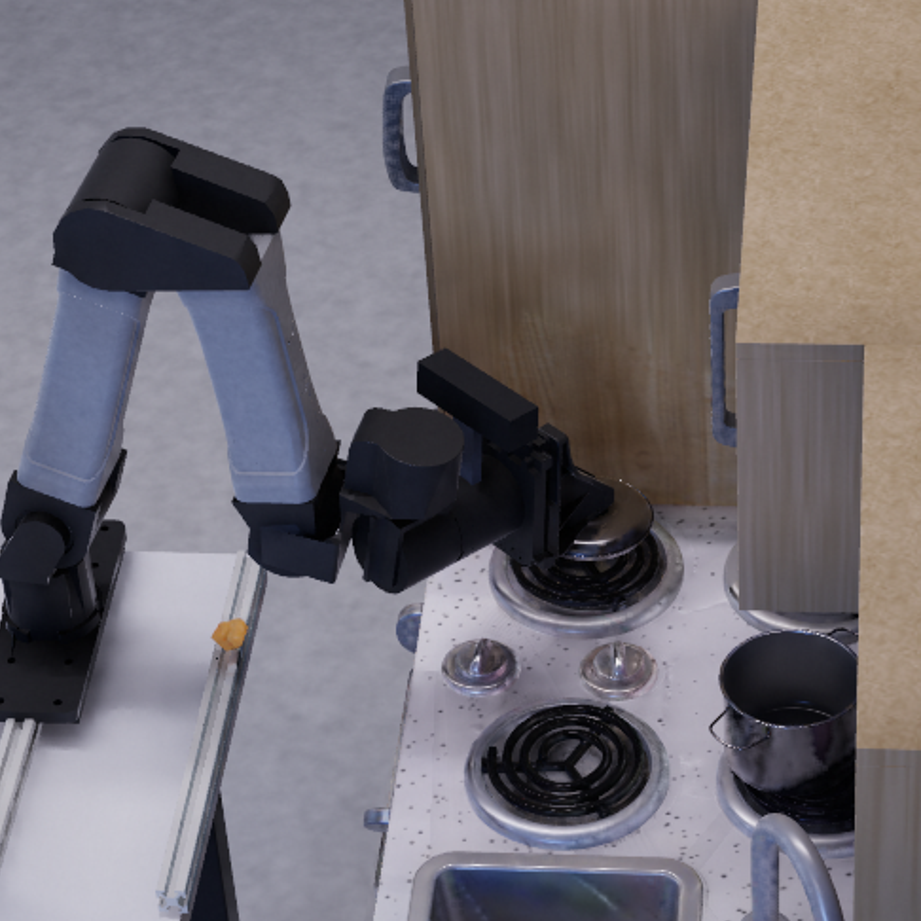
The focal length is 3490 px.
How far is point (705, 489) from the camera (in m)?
2.503
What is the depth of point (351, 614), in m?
3.357
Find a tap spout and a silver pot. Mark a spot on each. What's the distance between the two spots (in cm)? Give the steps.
Tap spout: pixel (817, 893), depth ≈ 197.2 cm
Silver pot: pixel (789, 724), depth ≈ 230.4 cm
Offset across the image ≈ 7.6 cm
Depth offset = 230.4 - 197.2 = 33.2 cm
Distance = sqrt(offset across the image^2 + depth offset^2) = sqrt(7.6^2 + 33.2^2) = 34.1 cm
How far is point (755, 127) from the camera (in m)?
2.117
